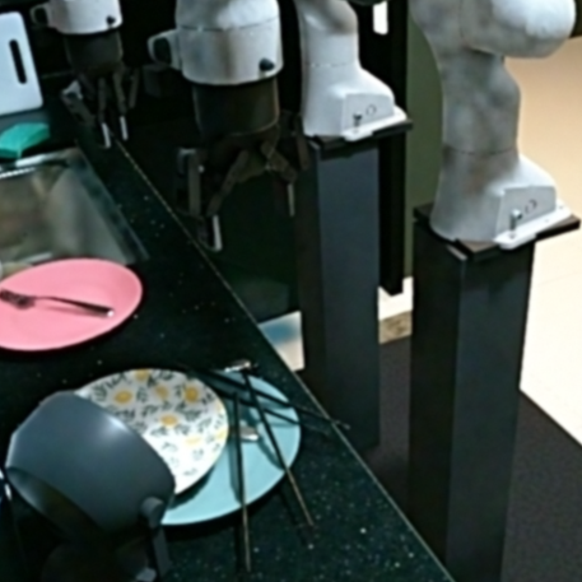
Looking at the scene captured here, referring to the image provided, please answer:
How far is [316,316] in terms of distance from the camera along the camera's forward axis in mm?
1875

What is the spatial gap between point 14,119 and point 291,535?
53.69 inches

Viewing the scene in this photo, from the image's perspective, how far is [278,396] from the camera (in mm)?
946

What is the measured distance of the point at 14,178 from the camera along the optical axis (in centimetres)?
168.6

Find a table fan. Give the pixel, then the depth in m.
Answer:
(101,459), 0.675 m

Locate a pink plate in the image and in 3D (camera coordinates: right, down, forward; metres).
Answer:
[31, 319], at (-0.356, 0.038, 1.144)

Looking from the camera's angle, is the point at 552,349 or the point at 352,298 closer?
the point at 352,298

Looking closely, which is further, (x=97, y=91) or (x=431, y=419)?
(x=431, y=419)

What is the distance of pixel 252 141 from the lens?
76.0 centimetres

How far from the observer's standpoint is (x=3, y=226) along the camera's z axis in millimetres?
1712

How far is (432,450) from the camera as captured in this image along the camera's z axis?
1.501 meters

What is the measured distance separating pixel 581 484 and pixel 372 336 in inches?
24.24

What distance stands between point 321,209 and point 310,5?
15.77 inches

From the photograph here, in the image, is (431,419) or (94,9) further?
(431,419)

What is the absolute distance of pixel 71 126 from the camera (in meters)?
1.788

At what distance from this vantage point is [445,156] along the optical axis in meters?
1.219

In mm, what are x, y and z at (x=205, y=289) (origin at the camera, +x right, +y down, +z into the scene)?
(-123, -2, 1192)

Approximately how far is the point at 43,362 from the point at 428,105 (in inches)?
68.14

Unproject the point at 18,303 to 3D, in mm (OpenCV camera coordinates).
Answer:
(-381, 18, 1166)
